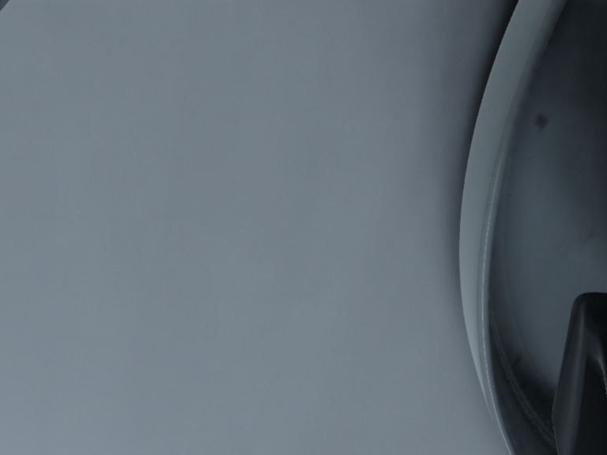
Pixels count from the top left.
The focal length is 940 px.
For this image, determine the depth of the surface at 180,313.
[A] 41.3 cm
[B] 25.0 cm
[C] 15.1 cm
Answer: [C] 15.1 cm
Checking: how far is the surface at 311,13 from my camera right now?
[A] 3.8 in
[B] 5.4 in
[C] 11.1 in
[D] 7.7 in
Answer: [B] 5.4 in
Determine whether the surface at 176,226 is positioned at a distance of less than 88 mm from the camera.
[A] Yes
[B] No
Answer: [B] No
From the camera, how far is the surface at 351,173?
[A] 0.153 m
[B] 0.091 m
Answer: [A] 0.153 m
